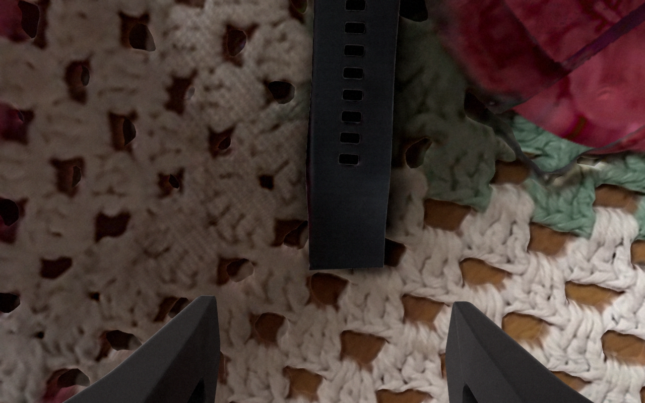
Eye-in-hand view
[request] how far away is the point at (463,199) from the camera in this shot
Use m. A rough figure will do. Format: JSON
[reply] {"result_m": 0.17}
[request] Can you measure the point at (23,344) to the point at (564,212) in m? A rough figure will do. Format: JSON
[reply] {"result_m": 0.15}
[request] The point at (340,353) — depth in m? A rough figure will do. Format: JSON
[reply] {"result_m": 0.18}
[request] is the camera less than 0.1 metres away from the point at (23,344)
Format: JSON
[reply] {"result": false}
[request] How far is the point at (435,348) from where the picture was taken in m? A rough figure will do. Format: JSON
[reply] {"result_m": 0.18}
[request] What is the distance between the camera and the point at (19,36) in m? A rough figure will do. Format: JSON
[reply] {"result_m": 0.17}
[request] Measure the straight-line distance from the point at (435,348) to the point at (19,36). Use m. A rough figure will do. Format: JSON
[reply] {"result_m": 0.14}
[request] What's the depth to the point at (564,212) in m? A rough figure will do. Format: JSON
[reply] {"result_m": 0.17}
